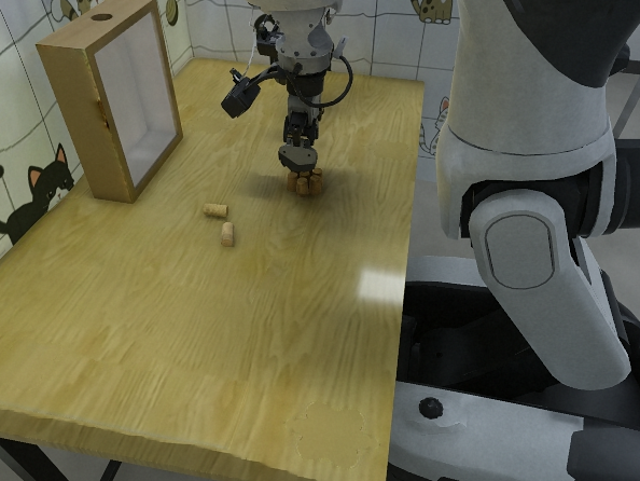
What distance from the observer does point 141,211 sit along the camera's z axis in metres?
0.811

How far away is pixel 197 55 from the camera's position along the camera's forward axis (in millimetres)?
1270

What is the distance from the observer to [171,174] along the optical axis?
89.2 centimetres

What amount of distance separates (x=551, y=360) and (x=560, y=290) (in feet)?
0.641

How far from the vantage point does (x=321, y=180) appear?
0.865 metres

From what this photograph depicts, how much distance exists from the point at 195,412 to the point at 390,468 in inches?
23.92

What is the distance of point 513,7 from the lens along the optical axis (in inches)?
20.80

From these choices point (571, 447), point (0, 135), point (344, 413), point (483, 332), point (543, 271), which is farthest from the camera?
point (483, 332)

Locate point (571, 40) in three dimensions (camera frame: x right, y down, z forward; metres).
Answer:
(0.281, -0.224, 0.539)

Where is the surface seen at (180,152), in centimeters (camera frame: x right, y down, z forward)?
(-27.6, -17.4, 94.5)

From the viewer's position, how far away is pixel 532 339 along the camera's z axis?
34.29 inches

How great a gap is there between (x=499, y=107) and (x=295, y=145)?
0.975 feet

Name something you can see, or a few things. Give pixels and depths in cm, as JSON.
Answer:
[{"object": "tall brown box", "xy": [115, 78], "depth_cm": 73.0}]

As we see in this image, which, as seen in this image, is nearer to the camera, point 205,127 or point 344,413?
point 344,413

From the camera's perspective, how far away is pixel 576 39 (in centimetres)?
53.7

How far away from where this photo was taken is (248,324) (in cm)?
64.7

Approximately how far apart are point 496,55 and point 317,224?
0.365 meters

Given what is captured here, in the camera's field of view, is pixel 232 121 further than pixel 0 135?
Yes
